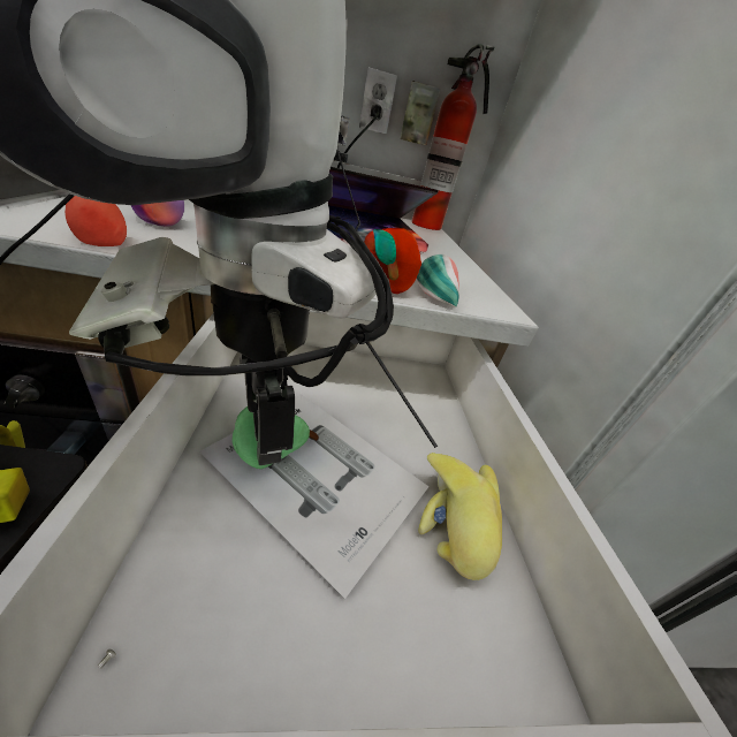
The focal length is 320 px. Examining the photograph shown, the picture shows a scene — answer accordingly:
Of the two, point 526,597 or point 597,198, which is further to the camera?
point 597,198

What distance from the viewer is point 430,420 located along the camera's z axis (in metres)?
0.479

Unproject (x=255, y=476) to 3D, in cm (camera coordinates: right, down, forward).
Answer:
(-12.0, 11.4, 34.4)

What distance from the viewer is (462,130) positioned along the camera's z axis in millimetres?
731

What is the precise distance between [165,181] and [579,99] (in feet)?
2.188

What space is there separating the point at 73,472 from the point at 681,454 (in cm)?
59.2

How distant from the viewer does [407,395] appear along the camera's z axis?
51.7 cm

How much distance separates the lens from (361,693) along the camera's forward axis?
0.228 meters

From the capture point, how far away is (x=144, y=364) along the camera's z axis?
0.153 meters

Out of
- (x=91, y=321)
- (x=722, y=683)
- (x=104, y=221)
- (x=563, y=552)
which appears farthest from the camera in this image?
(x=722, y=683)

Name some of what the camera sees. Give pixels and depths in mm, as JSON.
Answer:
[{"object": "fire extinguisher", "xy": [437, 172], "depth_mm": 778}, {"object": "yellow toy", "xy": [472, 555], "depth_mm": 277}]

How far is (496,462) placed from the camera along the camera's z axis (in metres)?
0.403

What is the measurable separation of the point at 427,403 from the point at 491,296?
0.190 meters

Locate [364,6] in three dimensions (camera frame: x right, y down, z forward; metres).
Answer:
(-0.009, -0.766, 0.686)

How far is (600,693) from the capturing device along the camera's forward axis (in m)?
0.234

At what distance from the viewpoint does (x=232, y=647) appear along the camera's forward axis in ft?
0.768

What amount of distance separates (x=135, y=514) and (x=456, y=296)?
1.288 feet

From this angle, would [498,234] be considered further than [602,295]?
Yes
